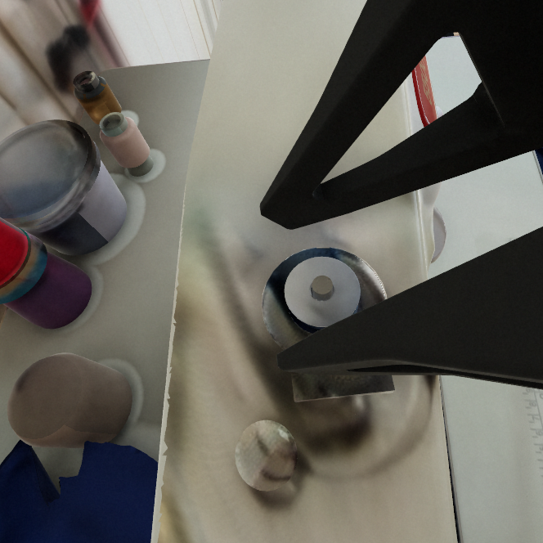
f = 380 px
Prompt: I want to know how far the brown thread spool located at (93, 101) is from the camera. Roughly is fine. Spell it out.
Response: forty-three centimetres

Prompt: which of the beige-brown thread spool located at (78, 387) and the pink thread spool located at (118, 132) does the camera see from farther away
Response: the pink thread spool

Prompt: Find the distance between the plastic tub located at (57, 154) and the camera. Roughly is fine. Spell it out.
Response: thirty-five centimetres

